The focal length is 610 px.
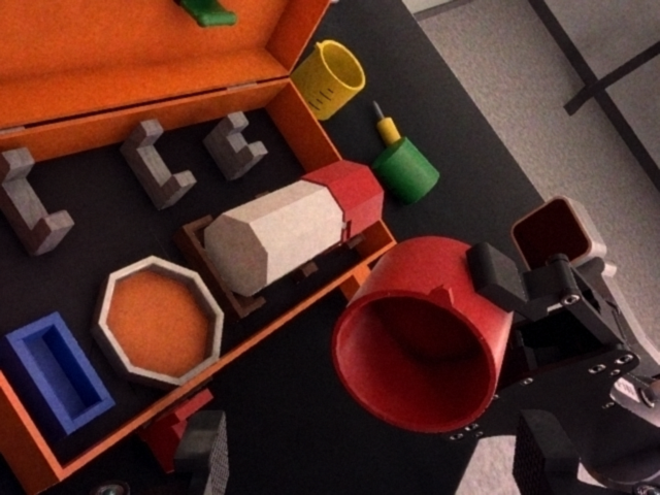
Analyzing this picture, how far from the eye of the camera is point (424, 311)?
0.236m

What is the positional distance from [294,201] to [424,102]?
0.347 meters

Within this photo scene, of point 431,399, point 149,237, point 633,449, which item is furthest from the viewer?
point 149,237

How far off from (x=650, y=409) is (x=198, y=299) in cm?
23.0

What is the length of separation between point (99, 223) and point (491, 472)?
1557 millimetres

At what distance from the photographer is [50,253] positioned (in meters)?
0.300

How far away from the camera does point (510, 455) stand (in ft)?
5.682

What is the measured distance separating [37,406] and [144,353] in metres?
0.065

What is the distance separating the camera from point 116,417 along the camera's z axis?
0.937 feet

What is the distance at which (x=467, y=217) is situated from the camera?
1.992ft

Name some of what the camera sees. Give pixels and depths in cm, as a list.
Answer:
- canister (243, 251): 33.5 cm
- red beaker (415, 365): 24.0 cm
- green beaker (399, 177): 50.8 cm

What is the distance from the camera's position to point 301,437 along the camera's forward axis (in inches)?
14.01

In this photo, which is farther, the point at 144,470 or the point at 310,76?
the point at 310,76

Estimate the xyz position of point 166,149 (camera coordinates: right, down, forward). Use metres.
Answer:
(-0.102, -0.061, 0.380)

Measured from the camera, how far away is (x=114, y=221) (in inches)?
13.08

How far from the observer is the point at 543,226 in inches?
14.57

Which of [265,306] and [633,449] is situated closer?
[633,449]

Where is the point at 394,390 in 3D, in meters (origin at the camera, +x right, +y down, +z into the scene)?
(0.024, 0.053, 0.225)
